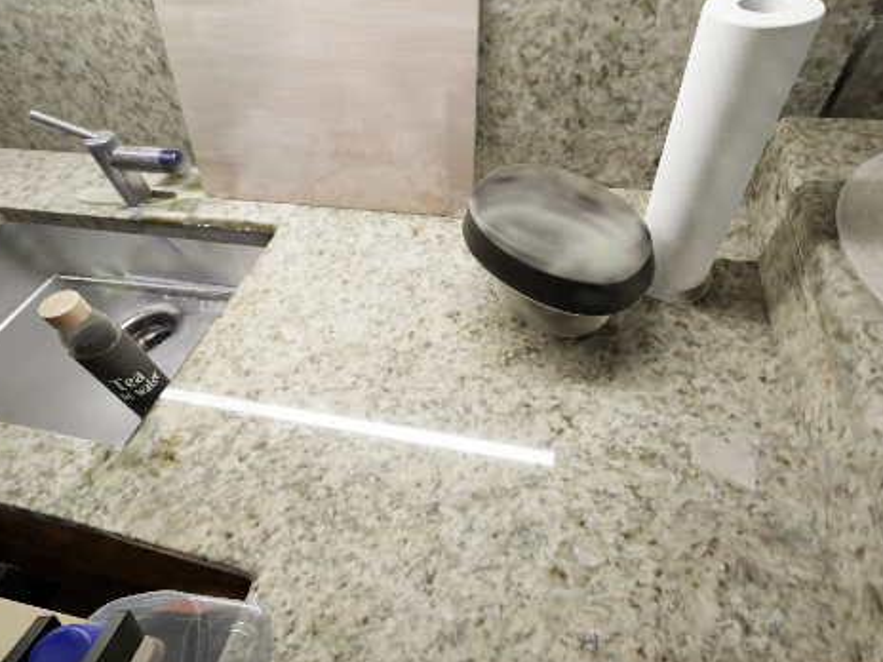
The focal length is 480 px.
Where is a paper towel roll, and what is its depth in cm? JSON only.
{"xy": [724, 145], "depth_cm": 44.2}
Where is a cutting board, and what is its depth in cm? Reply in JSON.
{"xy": [339, 50], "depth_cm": 64.1}
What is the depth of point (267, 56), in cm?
66.6
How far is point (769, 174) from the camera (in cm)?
62.6
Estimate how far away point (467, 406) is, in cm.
52.5
